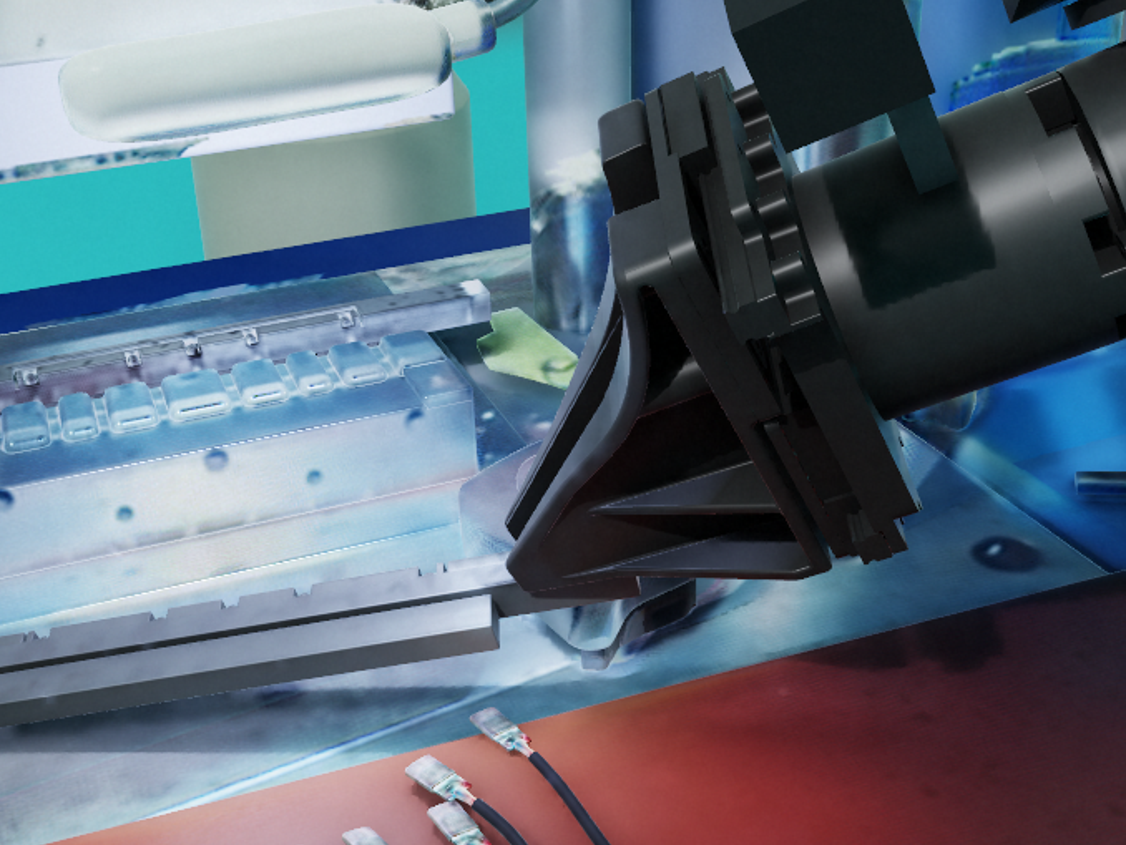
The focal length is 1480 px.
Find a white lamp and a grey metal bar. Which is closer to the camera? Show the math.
White lamp: at (105, 92), depth ≈ 29.7 cm
Grey metal bar: at (57, 681), depth ≈ 40.1 cm
Comparison: 29.7 < 40.1
Closer to the camera: white lamp
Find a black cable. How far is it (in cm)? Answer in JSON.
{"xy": [449, 819], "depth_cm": 35.9}
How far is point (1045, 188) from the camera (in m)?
0.282
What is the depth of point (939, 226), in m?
0.288
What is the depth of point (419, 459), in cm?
48.8
